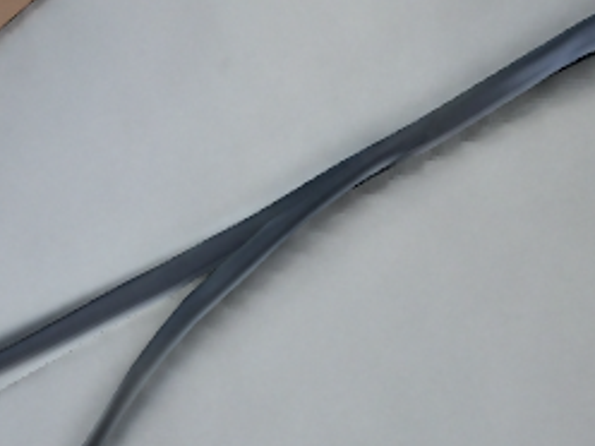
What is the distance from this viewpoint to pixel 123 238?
2.636 feet

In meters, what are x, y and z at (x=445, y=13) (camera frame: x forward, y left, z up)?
(0.824, -0.048, 0.068)

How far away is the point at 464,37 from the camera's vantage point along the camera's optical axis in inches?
32.43

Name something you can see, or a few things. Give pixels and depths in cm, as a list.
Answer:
- dark grey strap [250,243]: 79.6 cm

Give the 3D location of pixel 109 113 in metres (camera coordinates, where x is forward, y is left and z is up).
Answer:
(0.810, 0.060, 0.035)

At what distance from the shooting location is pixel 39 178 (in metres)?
0.80

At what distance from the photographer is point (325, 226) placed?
809mm

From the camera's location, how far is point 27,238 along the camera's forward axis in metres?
0.80

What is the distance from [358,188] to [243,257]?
0.05 metres

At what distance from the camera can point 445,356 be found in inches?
31.73

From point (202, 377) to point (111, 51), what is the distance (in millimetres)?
109

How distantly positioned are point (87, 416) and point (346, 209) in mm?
105

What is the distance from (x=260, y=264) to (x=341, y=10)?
87 millimetres

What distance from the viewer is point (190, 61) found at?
0.81m

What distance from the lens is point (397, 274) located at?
0.81m
